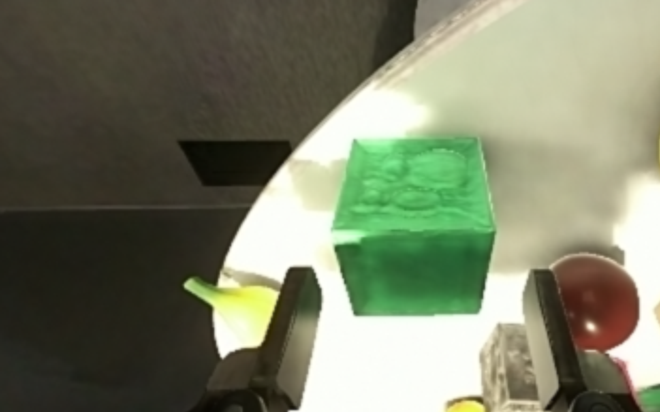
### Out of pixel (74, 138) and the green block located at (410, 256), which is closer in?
The green block located at (410, 256).

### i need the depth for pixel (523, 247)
Roughly 18.4 centimetres.

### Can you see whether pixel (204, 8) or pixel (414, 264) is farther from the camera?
Pixel (204, 8).

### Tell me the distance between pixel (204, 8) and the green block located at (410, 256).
Roughly 132.8 centimetres.

